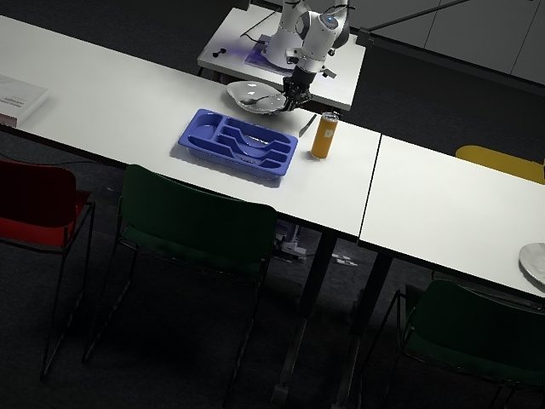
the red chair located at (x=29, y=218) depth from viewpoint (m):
2.72
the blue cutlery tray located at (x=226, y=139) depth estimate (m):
2.93
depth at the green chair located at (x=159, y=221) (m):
2.78
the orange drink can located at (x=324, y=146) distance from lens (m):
3.02
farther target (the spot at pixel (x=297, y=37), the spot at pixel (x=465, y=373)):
spot at pixel (x=297, y=37)
